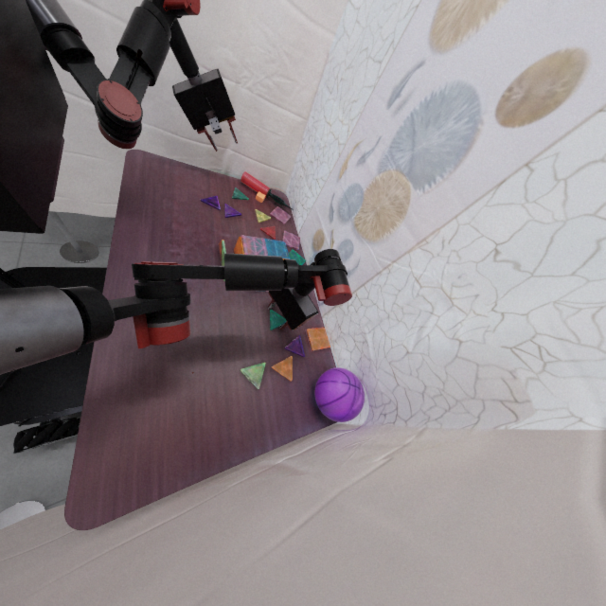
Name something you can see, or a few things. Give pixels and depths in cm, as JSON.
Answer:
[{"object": "purple ball", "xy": [337, 398], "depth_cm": 47.3}, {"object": "orange square tile", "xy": [319, 338], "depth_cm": 66.3}]

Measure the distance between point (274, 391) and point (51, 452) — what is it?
3.291ft

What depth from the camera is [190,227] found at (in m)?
0.64

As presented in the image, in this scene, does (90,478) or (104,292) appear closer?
(90,478)

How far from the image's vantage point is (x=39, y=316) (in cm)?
15.4

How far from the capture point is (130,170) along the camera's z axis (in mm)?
627

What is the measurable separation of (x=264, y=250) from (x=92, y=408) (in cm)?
53.3

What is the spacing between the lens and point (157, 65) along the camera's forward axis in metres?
0.38

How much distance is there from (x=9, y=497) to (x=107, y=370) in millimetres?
881

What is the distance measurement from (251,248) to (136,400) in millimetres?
464

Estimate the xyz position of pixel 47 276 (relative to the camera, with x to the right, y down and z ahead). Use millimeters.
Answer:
(-992, -101, 749)

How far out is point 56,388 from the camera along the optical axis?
2.088ft

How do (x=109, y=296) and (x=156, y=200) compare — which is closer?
(x=109, y=296)

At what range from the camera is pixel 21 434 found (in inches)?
26.37

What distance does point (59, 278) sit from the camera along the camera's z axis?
0.76 metres

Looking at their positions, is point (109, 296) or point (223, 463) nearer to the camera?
point (223, 463)

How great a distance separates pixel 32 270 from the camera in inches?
29.05

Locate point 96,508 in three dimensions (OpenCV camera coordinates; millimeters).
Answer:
(-344, 342, 320)
